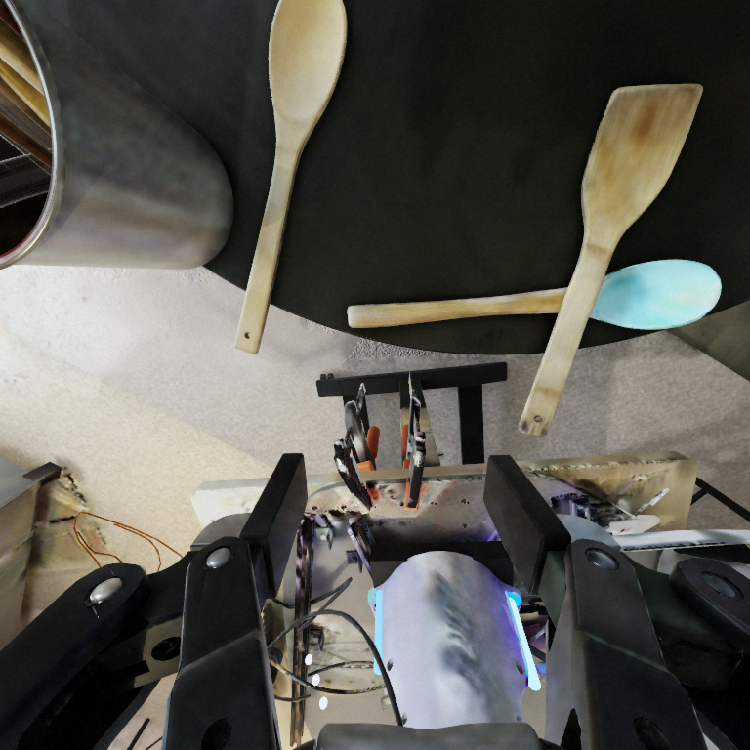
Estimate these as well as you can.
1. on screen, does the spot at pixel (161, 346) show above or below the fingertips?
above
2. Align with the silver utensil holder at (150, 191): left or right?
left
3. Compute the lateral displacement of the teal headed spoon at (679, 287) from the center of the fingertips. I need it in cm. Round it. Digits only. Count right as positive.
25
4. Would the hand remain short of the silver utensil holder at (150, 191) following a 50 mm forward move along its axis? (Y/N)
Y
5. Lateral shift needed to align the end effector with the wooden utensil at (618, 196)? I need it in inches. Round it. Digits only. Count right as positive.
8
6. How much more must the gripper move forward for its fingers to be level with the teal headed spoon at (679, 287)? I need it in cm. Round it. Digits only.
16
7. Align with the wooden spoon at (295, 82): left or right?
left
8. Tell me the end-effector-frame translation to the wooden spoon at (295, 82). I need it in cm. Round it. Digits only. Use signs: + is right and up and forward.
[-7, 23, 21]
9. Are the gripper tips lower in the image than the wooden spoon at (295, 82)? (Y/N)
Y
